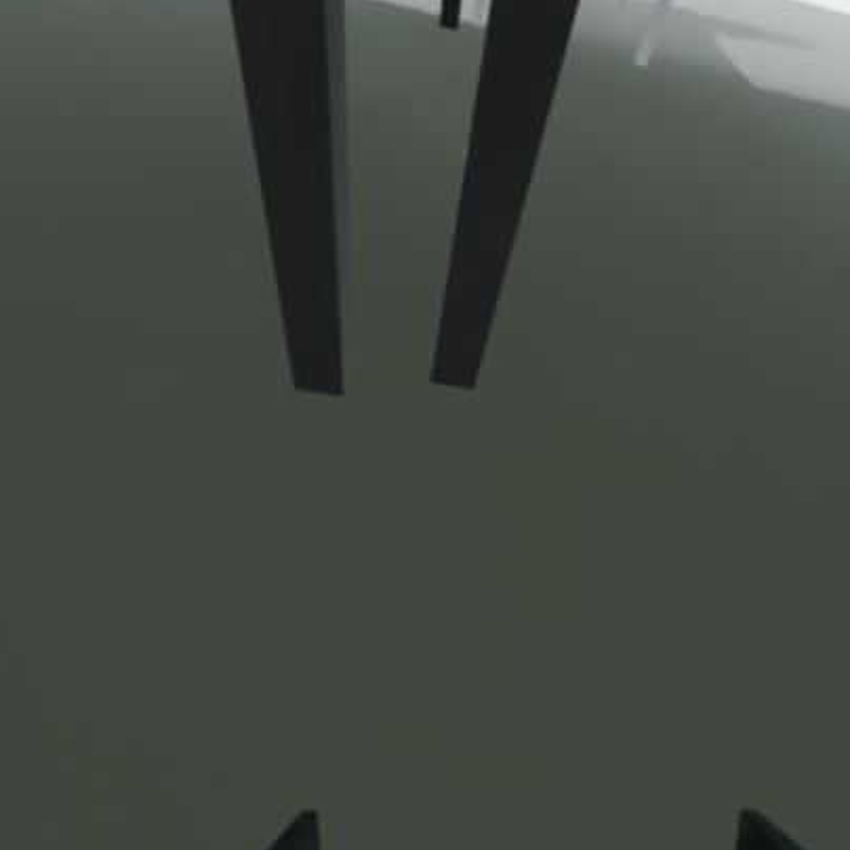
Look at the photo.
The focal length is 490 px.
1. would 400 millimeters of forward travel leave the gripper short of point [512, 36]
No
